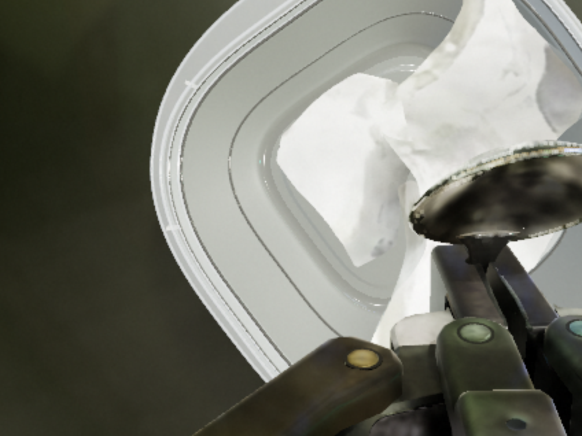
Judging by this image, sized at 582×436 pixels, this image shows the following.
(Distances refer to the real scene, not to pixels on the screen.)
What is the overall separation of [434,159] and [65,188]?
16.1 cm

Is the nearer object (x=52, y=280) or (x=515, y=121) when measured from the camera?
(x=515, y=121)

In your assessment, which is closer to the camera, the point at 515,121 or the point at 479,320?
the point at 479,320

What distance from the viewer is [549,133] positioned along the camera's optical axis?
295mm

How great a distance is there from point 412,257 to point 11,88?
188 mm

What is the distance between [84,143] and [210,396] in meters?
0.125

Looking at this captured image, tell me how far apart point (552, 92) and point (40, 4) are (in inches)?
8.63

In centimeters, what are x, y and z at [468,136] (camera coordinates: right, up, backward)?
(7.2, 3.3, -32.1)

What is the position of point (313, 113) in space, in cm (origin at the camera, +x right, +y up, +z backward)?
(1.0, 4.4, -33.2)

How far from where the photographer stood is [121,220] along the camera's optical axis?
0.359 m

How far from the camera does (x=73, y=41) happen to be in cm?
35.0

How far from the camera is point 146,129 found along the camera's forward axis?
0.353 metres

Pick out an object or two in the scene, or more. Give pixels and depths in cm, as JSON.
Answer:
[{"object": "metal spoon", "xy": [516, 183], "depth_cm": 13.8}]

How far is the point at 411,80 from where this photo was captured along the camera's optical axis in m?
0.303

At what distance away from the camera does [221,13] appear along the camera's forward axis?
34.5cm

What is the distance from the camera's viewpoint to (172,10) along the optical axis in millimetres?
346

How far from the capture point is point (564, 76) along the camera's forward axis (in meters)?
0.269
